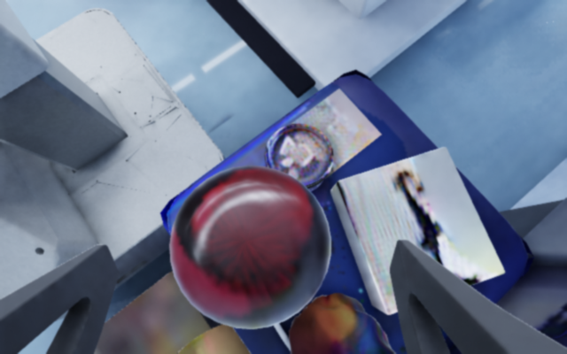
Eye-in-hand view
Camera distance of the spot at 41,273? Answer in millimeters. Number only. 446
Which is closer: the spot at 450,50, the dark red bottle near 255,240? dark red bottle near 255,240
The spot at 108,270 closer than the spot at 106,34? Yes.
